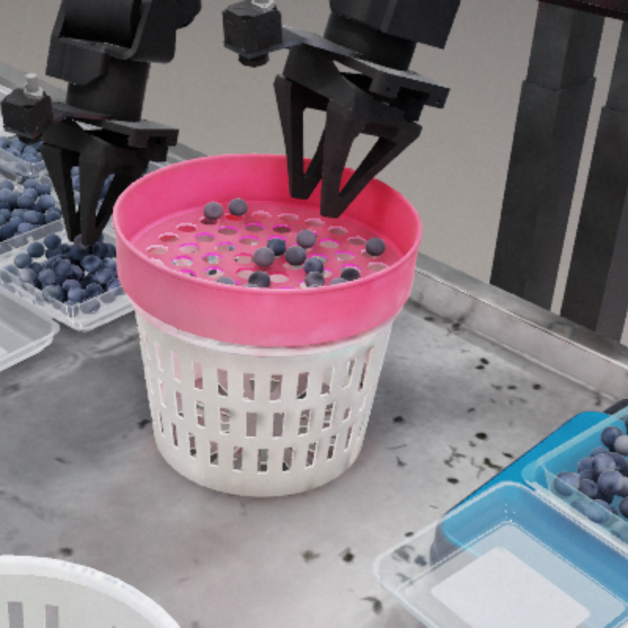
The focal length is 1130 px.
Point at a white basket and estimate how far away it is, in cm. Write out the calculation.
Position in the image: (264, 427)
Edges: (147, 394), (371, 403)
Span in the image = √((371 − 147)² + (403 − 394)²) = 224 px
Physical span ≈ 14.3 cm
Distance from the camera = focal length × physical span / span in the image = 1130 × 14.3 / 224 = 72.1 cm
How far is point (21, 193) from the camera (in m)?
1.01
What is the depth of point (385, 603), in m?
0.66
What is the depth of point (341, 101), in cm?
66.9
